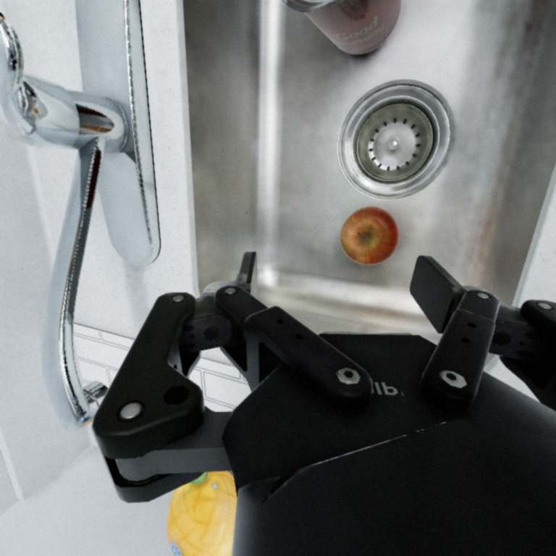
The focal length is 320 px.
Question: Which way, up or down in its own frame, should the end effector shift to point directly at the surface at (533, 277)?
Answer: down

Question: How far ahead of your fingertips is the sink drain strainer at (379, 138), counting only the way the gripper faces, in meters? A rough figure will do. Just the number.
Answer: 0.25

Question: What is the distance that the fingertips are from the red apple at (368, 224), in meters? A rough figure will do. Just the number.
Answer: 0.17

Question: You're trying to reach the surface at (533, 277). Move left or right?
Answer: right

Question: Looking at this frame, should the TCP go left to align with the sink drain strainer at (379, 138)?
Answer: No.

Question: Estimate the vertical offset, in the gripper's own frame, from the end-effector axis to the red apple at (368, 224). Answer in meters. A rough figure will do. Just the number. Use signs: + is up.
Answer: -0.03

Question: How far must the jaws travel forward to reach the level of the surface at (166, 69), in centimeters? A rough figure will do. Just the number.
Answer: 15

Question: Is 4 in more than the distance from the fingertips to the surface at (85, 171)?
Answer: No.

